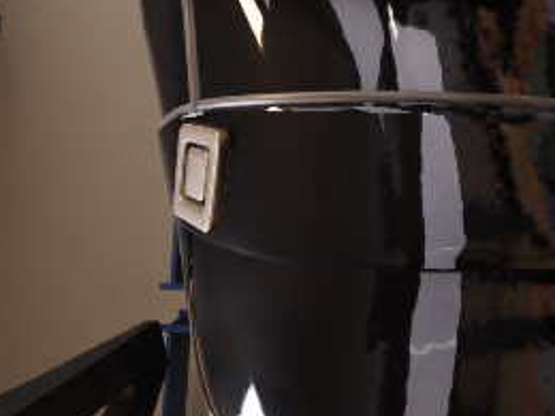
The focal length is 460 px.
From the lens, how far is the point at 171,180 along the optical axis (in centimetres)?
7.9

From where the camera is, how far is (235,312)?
0.206 feet

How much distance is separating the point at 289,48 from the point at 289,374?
0.129 ft

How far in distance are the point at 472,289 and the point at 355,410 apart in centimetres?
1.8

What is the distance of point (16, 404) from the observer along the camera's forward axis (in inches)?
3.05

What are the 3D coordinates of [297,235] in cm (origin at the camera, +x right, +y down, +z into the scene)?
(0.4, 0.3, 5.5)

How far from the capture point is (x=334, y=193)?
0.053 m

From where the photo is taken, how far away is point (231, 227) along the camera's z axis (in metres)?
0.063

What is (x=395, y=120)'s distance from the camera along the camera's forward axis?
49mm

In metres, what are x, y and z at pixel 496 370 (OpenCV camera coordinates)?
(0.024, 0.017, 0.044)

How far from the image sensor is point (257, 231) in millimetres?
59

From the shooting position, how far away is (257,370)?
5.8cm

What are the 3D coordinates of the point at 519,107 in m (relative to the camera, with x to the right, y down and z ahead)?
(0.028, -0.012, 0.047)

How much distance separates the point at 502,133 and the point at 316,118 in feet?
0.070

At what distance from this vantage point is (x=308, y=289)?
0.054 m
